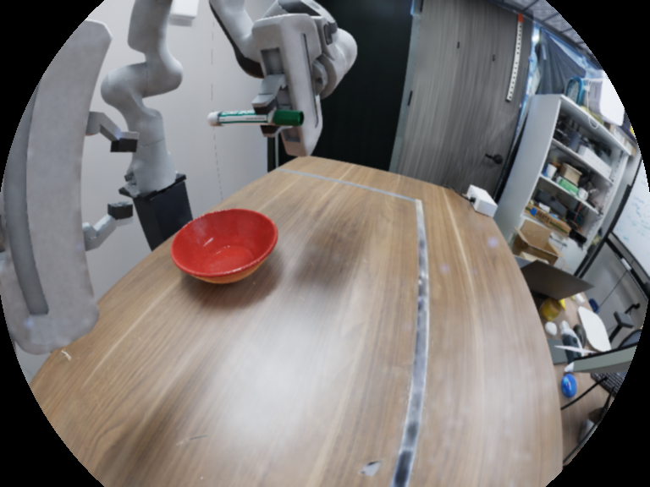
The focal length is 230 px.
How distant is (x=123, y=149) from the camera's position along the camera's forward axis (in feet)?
0.330

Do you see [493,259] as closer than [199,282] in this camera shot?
No

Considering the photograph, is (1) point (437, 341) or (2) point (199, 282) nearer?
(1) point (437, 341)

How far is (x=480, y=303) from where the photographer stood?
30.7 cm

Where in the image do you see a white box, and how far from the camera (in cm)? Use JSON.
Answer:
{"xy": [481, 198], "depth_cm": 58.6}

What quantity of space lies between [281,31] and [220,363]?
1.146 feet

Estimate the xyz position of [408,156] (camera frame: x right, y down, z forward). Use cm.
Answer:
(69.4, -72.2, 170.5)

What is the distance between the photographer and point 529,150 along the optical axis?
1.123 m

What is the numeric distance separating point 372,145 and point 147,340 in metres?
1.952

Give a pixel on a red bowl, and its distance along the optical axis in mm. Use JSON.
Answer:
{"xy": [255, 235], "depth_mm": 366}

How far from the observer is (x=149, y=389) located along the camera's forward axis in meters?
0.160

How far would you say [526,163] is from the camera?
116.7cm

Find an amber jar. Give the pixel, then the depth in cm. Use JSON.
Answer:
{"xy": [549, 305], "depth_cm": 44.4}

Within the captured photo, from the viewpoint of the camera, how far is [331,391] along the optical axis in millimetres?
200

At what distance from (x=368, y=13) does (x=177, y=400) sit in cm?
225.7

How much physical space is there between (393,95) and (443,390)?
190.2 centimetres

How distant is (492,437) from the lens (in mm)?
137

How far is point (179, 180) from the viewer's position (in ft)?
1.954

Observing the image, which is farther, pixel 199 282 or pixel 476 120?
pixel 476 120

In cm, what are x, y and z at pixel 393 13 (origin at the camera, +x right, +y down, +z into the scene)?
(53.7, -179.4, 104.4)
